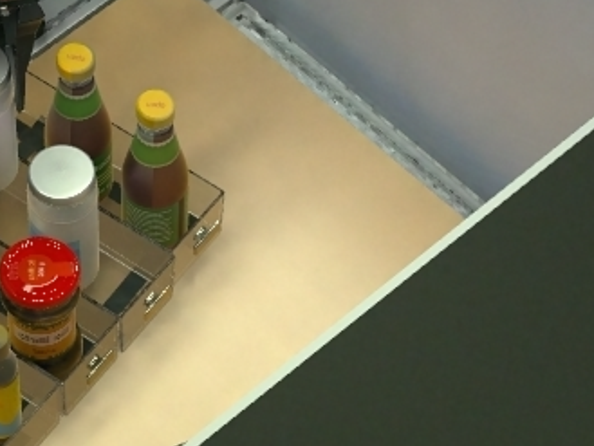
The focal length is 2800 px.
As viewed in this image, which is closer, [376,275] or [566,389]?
[566,389]

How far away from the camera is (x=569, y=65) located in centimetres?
234.0

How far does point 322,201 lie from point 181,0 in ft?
0.845

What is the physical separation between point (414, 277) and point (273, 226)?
3.679 feet

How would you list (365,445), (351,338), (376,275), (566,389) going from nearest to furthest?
(351,338)
(365,445)
(566,389)
(376,275)

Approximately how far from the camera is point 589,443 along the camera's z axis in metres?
1.813

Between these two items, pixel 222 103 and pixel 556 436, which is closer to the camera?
pixel 556 436

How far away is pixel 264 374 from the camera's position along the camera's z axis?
7.865ft

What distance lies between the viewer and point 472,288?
1.437 m

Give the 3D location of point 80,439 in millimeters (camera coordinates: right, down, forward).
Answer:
(-182, 182, 2354)

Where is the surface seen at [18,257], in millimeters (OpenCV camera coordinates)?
(-227, 28, 2286)

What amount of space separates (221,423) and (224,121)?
1249 mm

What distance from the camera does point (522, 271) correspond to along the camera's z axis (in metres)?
1.480

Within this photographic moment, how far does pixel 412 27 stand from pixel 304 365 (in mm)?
1182

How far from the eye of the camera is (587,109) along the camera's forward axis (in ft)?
7.730

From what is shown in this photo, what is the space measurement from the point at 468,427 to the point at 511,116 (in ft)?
2.905

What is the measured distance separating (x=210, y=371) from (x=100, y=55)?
1.152 feet

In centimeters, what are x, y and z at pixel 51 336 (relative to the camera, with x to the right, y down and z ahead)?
(-20.3, 9.4, 231.8)

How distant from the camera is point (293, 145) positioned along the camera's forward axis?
2.532 meters

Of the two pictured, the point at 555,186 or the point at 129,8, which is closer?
the point at 555,186

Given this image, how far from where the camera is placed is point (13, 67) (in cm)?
228.9

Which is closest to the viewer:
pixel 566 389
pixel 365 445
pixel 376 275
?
pixel 365 445

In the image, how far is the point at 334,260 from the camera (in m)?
2.465
